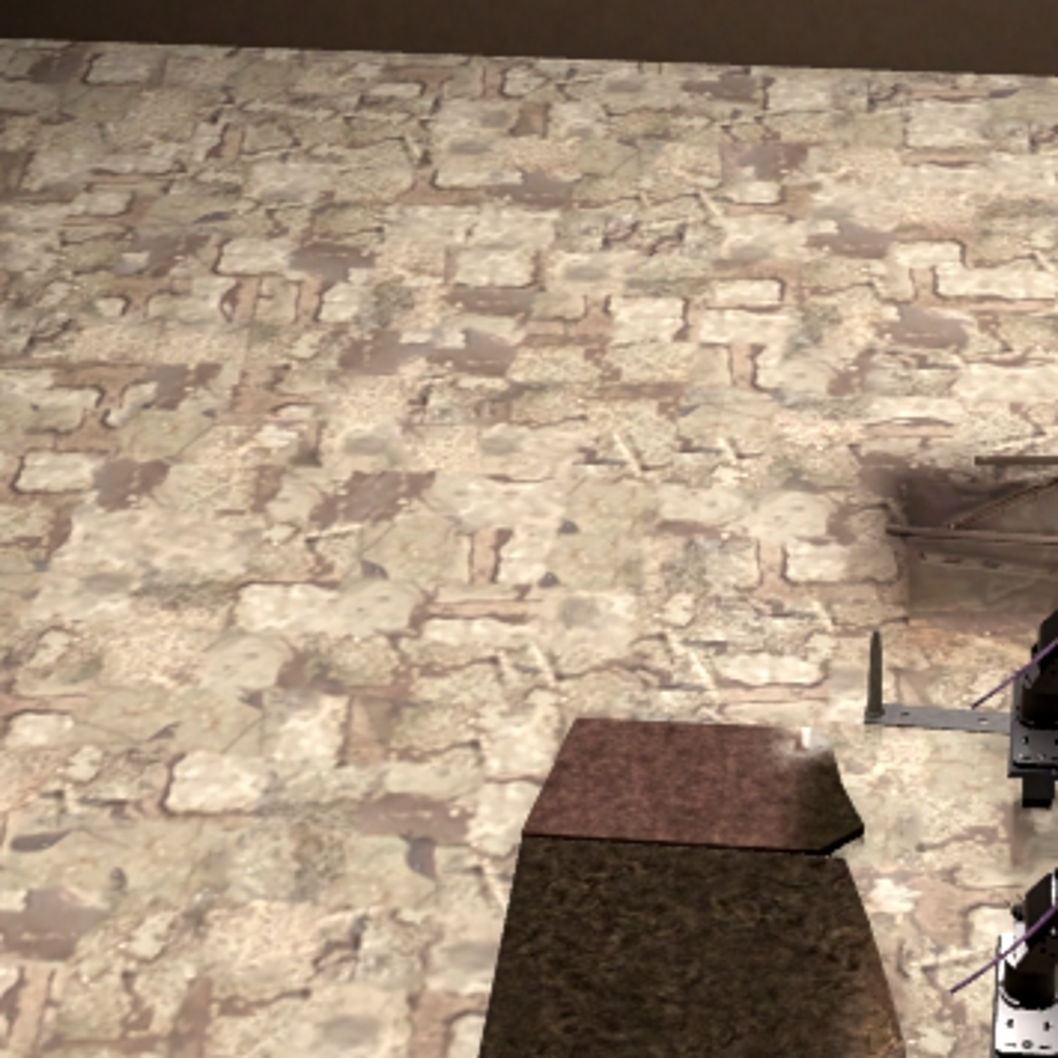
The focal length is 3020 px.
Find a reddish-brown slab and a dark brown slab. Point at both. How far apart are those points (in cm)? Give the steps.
Reddish-brown slab: at (618, 791), depth ≈ 386.8 cm
Dark brown slab: at (695, 982), depth ≈ 357.1 cm
Difference across the image ≈ 24.2 cm
Depth difference = 386.8 - 357.1 = 29.7 cm
Distance = √(difference across the image² + depth difference²) = √(24.2² + 29.7²) = 38.3 cm
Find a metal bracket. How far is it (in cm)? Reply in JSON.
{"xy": [931, 716], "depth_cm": 401.0}
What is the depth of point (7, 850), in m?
3.810
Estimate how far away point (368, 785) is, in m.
3.911
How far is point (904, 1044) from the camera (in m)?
3.484
